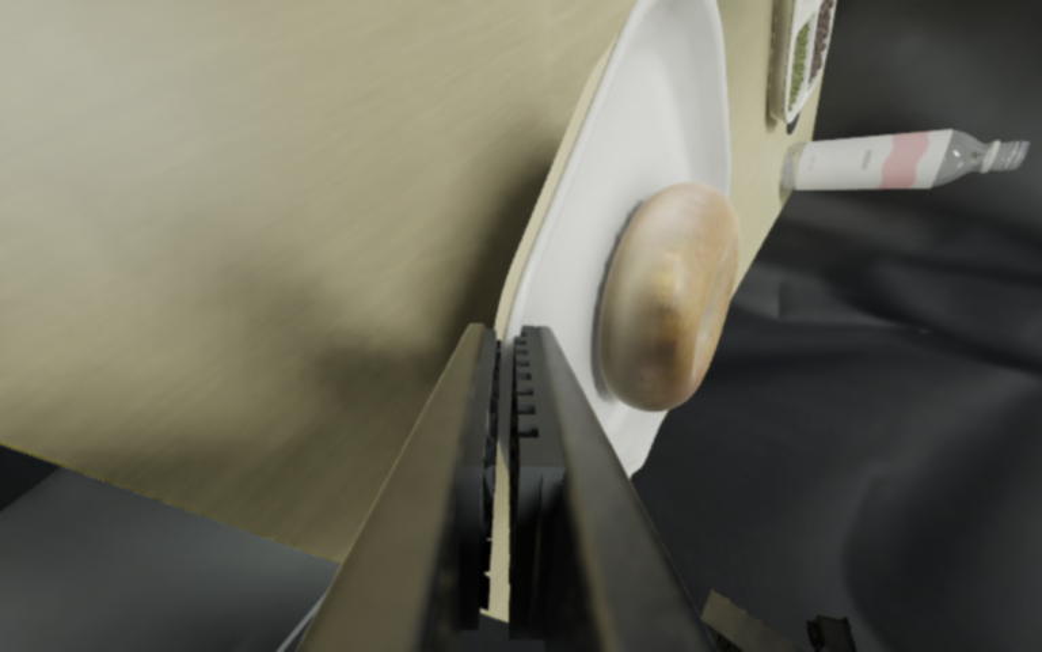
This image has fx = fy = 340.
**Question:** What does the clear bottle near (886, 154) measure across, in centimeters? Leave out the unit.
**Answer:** 6.4

